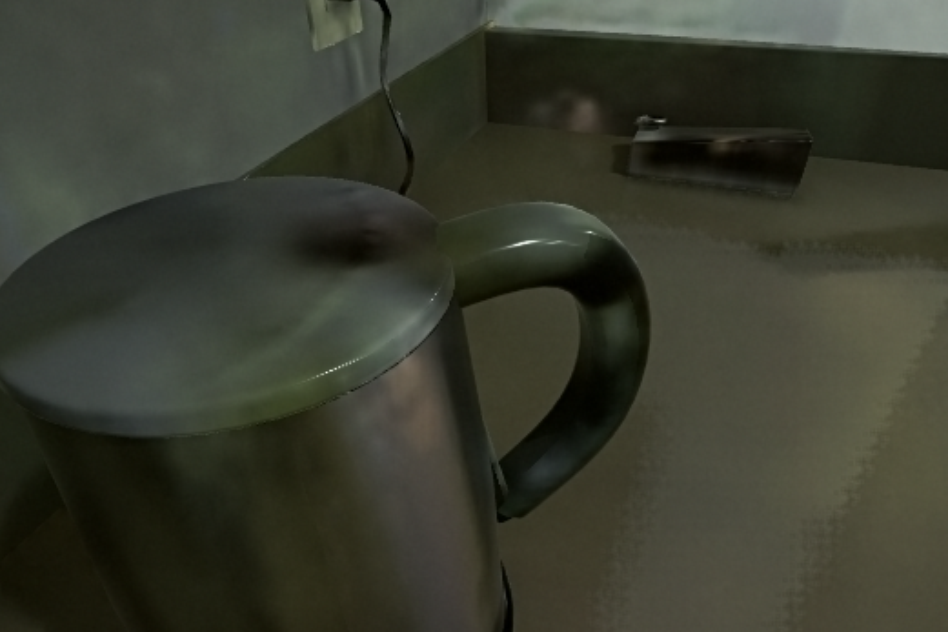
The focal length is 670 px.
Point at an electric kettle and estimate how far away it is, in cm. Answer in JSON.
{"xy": [215, 410], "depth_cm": 13.5}
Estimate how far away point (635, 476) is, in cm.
39.1
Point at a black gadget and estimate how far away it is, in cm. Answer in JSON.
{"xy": [679, 159], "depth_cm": 67.2}
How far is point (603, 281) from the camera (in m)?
0.197
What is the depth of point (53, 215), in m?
0.356
